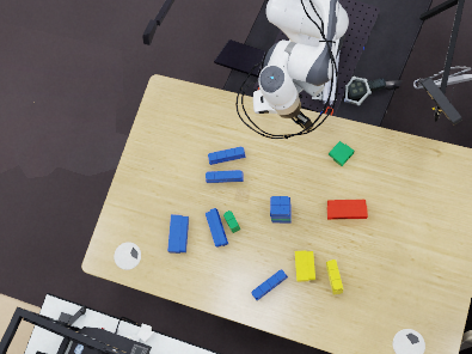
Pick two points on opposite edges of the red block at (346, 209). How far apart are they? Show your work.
Actual span ≈ 12.3 cm
Edges: (327, 210), (366, 208)
Span in pixels = √((366 - 327)² + (210 - 208)²) = 39 px
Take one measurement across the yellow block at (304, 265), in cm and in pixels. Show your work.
Actual span ≈ 9.4 cm
Edges: (303, 251), (306, 280)
Span in pixels = √((306 - 303)² + (280 - 251)²) = 29 px
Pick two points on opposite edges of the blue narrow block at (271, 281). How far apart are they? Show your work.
Actual span ≈ 12.7 cm
Edges: (253, 296), (285, 272)
Span in pixels = √((285 - 253)² + (296 - 272)²) = 40 px
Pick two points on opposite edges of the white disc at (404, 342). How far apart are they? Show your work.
Actual span ≈ 9.0 cm
Edges: (393, 342), (423, 342)
Span in pixels = 423 - 393 = 30 px
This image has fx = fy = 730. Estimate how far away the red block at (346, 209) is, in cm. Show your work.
Depth = focal length × actual span / span in pixels = 730 × 12.3 / 39 = 230.2 cm
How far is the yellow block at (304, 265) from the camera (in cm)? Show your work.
Depth = focal length × actual span / span in pixels = 730 × 9.4 / 29 = 236.6 cm
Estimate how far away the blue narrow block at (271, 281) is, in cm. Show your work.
Depth = focal length × actual span / span in pixels = 730 × 12.7 / 40 = 231.8 cm
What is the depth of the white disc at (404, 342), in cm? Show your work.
Depth = focal length × actual span / span in pixels = 730 × 9.0 / 30 = 219.0 cm
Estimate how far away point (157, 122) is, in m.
2.613
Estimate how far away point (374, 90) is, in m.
2.569
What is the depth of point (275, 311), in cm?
232.8
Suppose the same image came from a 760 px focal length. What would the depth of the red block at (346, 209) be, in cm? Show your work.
Depth = focal length × actual span / span in pixels = 760 × 12.3 / 39 = 239.7 cm
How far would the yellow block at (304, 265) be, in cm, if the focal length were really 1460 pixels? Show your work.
Depth = focal length × actual span / span in pixels = 1460 × 9.4 / 29 = 473.2 cm
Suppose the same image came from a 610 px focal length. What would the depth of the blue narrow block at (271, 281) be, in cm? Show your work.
Depth = focal length × actual span / span in pixels = 610 × 12.7 / 40 = 193.7 cm
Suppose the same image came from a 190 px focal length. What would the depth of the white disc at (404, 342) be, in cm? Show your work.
Depth = focal length × actual span / span in pixels = 190 × 9.0 / 30 = 57.0 cm
